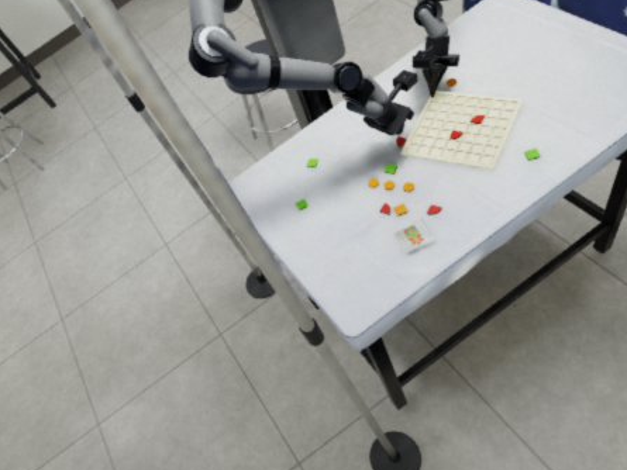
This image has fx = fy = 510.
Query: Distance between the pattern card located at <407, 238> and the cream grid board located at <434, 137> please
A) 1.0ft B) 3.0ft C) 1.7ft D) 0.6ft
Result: A) 1.0ft
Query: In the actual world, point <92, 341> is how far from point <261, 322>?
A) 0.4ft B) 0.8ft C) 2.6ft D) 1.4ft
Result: C) 2.6ft
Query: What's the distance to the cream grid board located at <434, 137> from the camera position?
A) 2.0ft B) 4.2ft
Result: B) 4.2ft
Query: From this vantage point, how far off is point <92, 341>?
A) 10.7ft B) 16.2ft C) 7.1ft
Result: C) 7.1ft
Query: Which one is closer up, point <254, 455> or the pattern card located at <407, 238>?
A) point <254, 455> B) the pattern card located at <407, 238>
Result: B) the pattern card located at <407, 238>
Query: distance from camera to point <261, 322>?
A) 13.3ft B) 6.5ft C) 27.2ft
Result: B) 6.5ft
